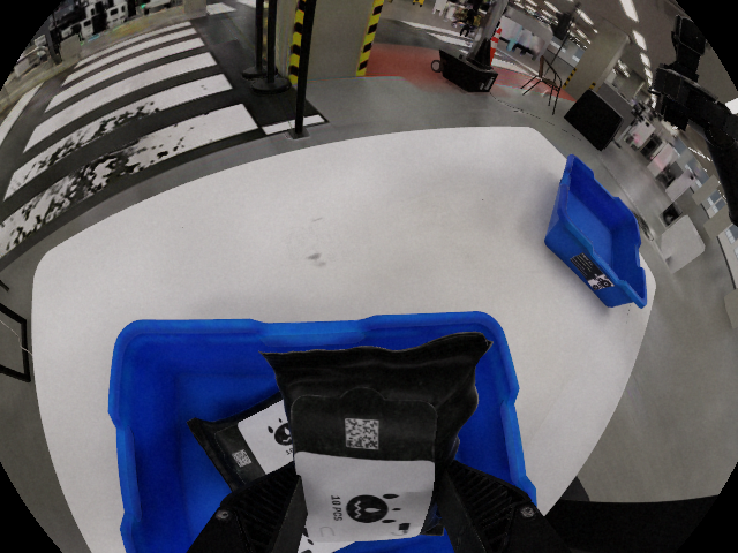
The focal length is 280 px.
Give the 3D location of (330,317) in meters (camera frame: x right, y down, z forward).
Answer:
(-0.039, 0.041, 0.281)

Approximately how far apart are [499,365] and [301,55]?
60.61 inches

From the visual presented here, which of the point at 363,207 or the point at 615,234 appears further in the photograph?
the point at 615,234

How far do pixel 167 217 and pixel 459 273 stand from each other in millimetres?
378

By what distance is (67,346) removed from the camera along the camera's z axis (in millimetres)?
185

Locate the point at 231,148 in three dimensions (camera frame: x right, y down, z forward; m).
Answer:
(-0.800, -0.747, 1.403)

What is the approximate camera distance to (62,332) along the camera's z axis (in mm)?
189

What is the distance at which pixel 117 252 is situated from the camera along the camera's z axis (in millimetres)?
253

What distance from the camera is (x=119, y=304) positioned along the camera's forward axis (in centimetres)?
22.8

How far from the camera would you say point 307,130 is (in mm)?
1572

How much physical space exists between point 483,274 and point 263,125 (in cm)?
175.3

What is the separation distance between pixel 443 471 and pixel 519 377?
249mm

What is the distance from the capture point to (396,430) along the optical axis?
87 mm

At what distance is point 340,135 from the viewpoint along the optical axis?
163.8 cm

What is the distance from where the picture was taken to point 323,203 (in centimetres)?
35.0

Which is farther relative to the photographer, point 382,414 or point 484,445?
point 484,445

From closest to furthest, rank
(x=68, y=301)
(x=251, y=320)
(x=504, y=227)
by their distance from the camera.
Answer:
1. (x=251, y=320)
2. (x=68, y=301)
3. (x=504, y=227)
